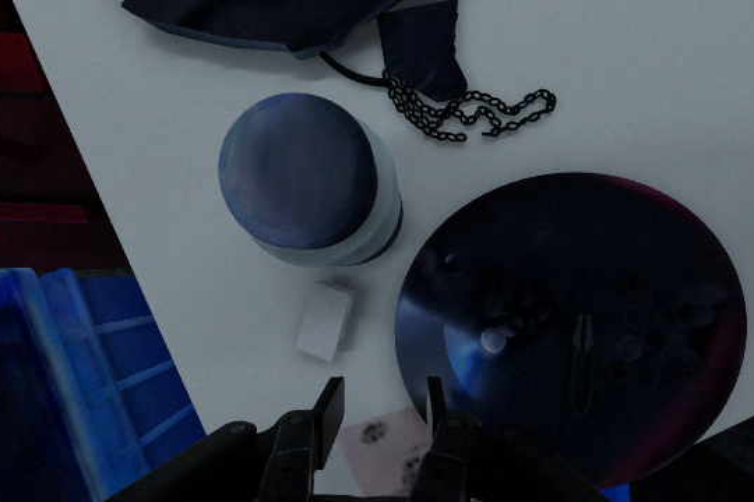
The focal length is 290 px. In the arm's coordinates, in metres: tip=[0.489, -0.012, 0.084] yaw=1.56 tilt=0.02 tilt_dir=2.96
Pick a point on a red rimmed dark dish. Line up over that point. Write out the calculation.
Red rimmed dark dish: at (538, 211)
Going straight down, the gripper lands at: (394, 345)
Offset right in the image ≈ 0.114 m
Offset up in the image ≈ 0.107 m
Image right, in the arm's axes = (cos(yaw), sin(yaw)) = (cos(1.56), sin(1.56)) = (0.011, 1.000)
Image up, in the arm's axes = (-sin(yaw), cos(yaw)) = (-1.000, 0.011)
Move = offset right × image right + offset up × image up = 0.114 × (0.011, 1.000) + 0.107 × (-1.000, 0.011) = (-0.106, 0.115) m
New position = tip + move = (0.489, -0.012) + (-0.106, 0.115) = (0.383, 0.103) m
Length of the move = √((-0.106)² + 0.115²) = 0.156 m
Already lined up (within 0.02 m)? 0.156 ≥ 0.02, so no
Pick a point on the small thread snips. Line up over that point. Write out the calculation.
Small thread snips: at (591, 357)
Going straight down, the gripper lands at: (394, 345)
Offset right in the image ≈ 0.150 m
Offset up in the image ≈ -0.004 m
Image right, in the arm's axes = (cos(yaw), sin(yaw)) = (cos(1.56), sin(1.56)) = (0.011, 1.000)
Image up, in the arm's axes = (-sin(yaw), cos(yaw)) = (-1.000, 0.011)
Move = offset right × image right + offset up × image up = 0.150 × (0.011, 1.000) + (-0.004) × (-1.000, 0.011) = (0.006, 0.150) m
New position = tip + move = (0.489, -0.012) + (0.006, 0.150) = (0.495, 0.138) m
Length of the move = √(0.006² + 0.150²) = 0.150 m
Already lined up (within 0.02 m)? 0.150 ≥ 0.02, so no
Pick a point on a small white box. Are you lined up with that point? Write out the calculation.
Small white box: at (330, 296)
Going straight down, the gripper lands at: (394, 345)
Offset right in the image ≈ -0.045 m
Offset up in the image ≈ 0.043 m
Image right, in the arm's axes = (cos(yaw), sin(yaw)) = (cos(1.56), sin(1.56)) = (0.011, 1.000)
Image up, in the arm's axes = (-sin(yaw), cos(yaw)) = (-1.000, 0.011)
Move = offset right × image right + offset up × image up = -0.045 × (0.011, 1.000) + 0.043 × (-1.000, 0.011) = (-0.043, -0.045) m
New position = tip + move = (0.489, -0.012) + (-0.043, -0.045) = (0.446, -0.057) m
Length of the move = √((-0.043)² + (-0.045)²) = 0.062 m
Lined up (within 0.02 m)? 0.062 ≥ 0.02, so no
